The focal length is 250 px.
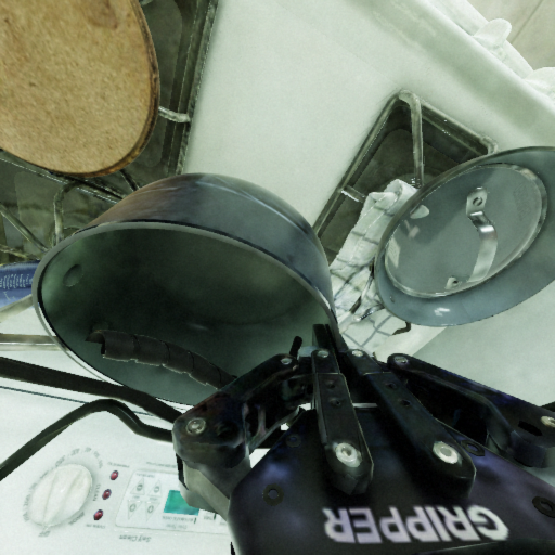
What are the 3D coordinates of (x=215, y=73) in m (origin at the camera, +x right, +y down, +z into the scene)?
(-0.058, -0.191, 0.231)

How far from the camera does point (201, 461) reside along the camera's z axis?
0.073 meters

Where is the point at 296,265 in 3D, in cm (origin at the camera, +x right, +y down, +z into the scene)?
(0.8, -0.5, 10.8)

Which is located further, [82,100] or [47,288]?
[82,100]

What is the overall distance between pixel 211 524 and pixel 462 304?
42.8 centimetres

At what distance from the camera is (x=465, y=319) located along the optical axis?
313mm

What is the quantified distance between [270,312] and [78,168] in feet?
0.749

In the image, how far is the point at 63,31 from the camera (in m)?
0.182

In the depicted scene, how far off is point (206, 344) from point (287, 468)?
0.599 ft

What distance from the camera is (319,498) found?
0.198 ft

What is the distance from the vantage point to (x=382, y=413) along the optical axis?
8.6cm

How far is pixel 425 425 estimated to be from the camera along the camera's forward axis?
7.1 centimetres

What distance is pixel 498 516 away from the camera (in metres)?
0.056

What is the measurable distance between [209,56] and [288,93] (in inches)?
3.06

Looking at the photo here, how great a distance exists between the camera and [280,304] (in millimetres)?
226

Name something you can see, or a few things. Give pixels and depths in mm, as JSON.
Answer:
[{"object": "frying pan", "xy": [500, 292], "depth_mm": 306}, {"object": "oven knob", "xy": [57, 499], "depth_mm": 258}, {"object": "stove grate", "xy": [189, 118], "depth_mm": 247}]

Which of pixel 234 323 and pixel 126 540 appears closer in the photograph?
pixel 234 323

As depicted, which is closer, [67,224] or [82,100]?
[82,100]
